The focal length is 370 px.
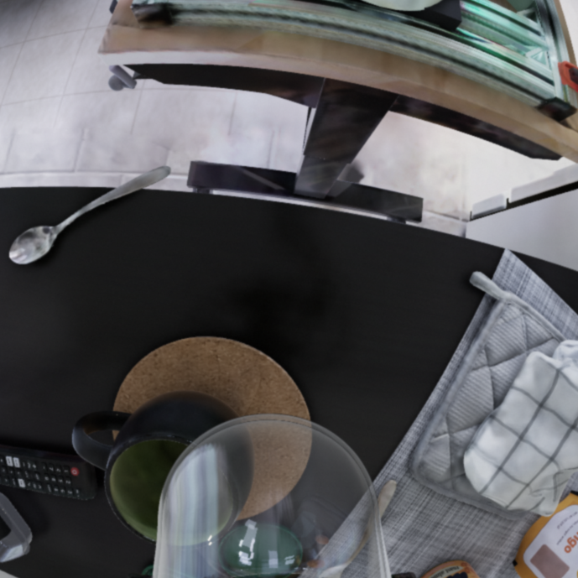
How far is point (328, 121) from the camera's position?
49.3 centimetres

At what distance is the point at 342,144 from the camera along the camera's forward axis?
569mm

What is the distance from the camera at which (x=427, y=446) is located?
0.316 metres

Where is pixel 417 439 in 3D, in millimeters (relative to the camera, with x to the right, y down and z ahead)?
(126, 142, 324)

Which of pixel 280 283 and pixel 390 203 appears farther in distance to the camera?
pixel 390 203

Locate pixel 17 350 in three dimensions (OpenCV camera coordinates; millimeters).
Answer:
(-272, 56, 299)

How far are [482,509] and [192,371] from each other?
1.162ft

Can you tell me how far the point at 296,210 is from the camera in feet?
1.046

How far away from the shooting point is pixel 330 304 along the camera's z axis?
32.0 centimetres

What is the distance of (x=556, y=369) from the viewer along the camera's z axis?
0.922 ft

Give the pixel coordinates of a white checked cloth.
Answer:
(521, 458)

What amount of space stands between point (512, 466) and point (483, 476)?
3.1 cm

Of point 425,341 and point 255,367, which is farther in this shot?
point 425,341

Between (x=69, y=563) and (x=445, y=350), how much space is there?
19.18 inches

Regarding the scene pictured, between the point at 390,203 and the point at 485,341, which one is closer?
the point at 485,341

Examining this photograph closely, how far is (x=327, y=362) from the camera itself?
0.320 meters

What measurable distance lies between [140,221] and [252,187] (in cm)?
66.0

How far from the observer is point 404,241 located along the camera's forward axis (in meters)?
0.325
